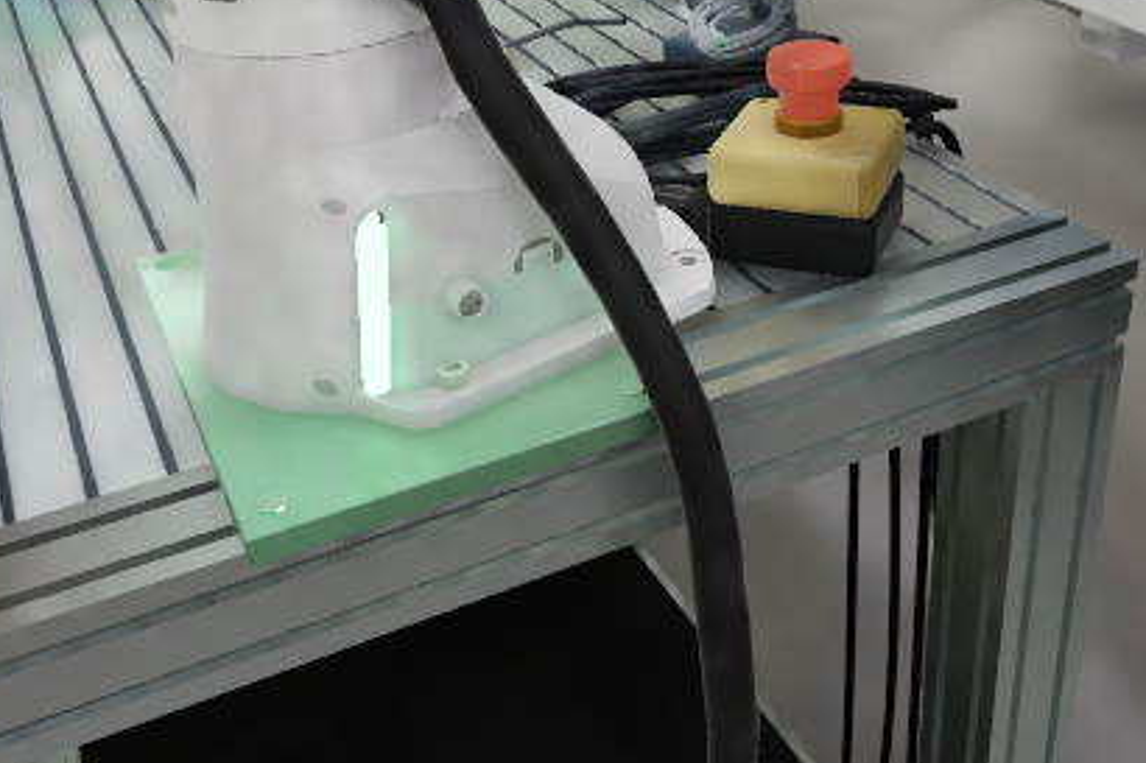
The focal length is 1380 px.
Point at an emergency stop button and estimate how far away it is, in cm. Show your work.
Location: (792, 188)
Edge pixels: (738, 263), (867, 106)
Size in the image = sqrt((867 - 738)^2 + (263 - 106)^2) = 203 px
Physical size ≈ 9.7 cm
Depth = focal length * physical size / size in the image = 1380 * 9.7 / 203 = 65.9 cm
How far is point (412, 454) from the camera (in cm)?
51.6
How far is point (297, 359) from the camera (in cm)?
53.7
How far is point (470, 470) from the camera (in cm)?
50.8
